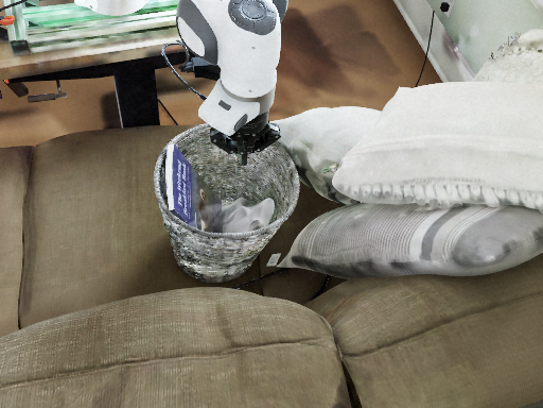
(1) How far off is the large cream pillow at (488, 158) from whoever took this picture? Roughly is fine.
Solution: Roughly 92 centimetres from the viewpoint.
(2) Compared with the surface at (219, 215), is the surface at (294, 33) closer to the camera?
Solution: No
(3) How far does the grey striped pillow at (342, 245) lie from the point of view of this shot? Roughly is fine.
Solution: Roughly 108 centimetres.
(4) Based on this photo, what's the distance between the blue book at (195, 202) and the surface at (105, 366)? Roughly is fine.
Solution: ~45 centimetres
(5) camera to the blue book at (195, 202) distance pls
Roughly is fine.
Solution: The camera is 115 centimetres from the blue book at (195, 202).
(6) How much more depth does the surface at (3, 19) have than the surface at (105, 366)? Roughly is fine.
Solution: The surface at (3, 19) sits 50 centimetres further back.
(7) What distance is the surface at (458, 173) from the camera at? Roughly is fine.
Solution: Roughly 93 centimetres.
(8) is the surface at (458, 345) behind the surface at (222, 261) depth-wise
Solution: No
